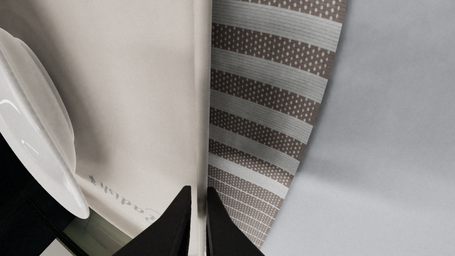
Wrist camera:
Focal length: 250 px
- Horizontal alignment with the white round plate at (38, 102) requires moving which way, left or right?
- Left
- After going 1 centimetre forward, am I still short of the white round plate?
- Yes
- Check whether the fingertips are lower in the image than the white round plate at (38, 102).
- Yes
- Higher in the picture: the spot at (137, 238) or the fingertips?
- The fingertips
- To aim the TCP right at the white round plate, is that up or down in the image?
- Up
